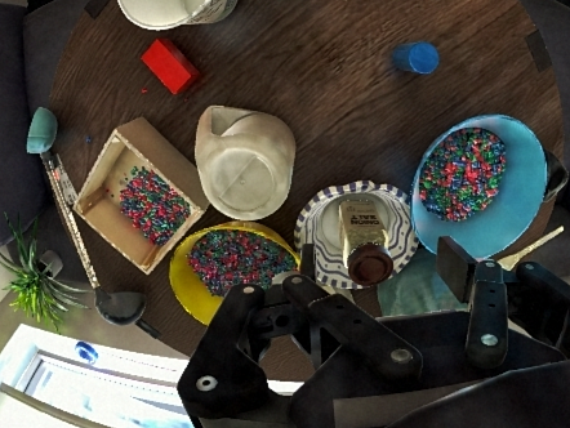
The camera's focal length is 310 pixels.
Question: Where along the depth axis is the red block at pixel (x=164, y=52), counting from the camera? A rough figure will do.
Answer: 0.27 m

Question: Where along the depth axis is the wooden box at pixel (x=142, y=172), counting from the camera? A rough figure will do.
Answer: 0.36 m

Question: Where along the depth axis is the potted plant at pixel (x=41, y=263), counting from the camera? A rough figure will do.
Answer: 0.99 m

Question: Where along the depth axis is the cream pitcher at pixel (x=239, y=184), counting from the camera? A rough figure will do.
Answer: 0.26 m

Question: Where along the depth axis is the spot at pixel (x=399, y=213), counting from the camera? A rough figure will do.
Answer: 0.35 m

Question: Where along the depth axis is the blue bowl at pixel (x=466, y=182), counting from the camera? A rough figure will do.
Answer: 0.32 m

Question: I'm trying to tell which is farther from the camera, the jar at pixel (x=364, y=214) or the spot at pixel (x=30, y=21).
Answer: the spot at pixel (x=30, y=21)

